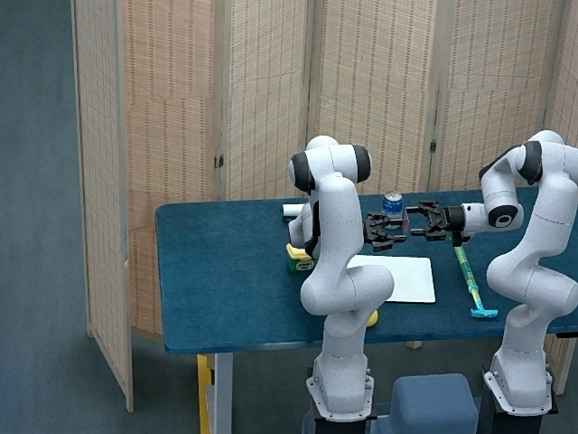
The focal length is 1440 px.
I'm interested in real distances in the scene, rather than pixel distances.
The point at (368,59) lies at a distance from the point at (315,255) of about 93 centimetres.
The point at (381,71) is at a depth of 476 centimetres.
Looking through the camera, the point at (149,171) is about 479 centimetres away.
